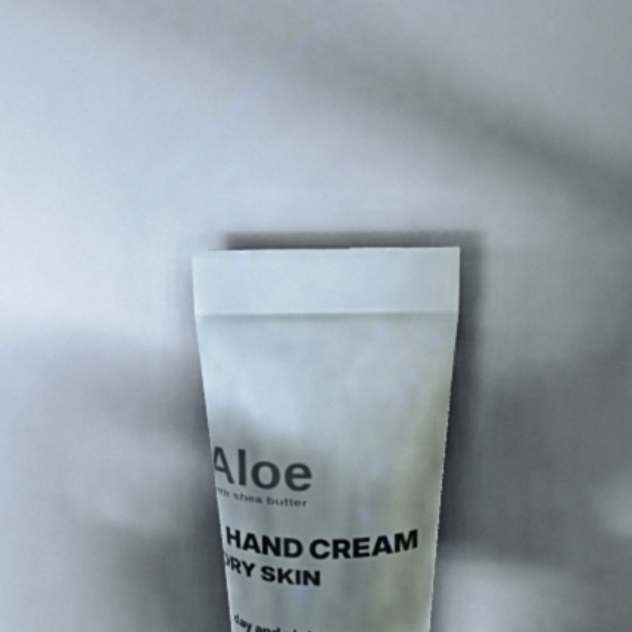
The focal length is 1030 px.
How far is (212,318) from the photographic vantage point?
131 mm

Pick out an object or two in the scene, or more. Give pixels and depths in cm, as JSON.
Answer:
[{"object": "white tube", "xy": [326, 453], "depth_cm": 12.8}]

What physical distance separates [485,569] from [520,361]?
31 mm

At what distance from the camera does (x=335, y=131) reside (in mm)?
133

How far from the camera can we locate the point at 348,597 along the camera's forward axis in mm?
129

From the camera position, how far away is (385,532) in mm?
129

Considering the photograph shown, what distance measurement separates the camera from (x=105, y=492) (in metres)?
0.14

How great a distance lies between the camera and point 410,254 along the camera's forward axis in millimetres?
128

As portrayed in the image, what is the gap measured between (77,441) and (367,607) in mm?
46

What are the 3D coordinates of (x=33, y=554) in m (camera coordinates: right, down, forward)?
(-0.040, 0.034, 0.147)

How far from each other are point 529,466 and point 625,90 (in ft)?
0.17

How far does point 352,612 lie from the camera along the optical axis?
12.9 centimetres

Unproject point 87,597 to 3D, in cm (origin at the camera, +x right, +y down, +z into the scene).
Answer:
(-3.3, 4.1, 14.8)

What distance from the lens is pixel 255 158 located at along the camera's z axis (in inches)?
5.26

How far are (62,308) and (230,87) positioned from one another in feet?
0.12
